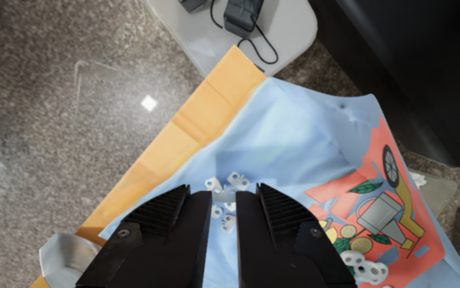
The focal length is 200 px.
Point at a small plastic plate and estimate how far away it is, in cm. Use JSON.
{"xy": [220, 198], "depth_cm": 14.0}
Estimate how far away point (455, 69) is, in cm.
41.2
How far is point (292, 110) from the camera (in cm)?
15.2
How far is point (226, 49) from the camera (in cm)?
37.7
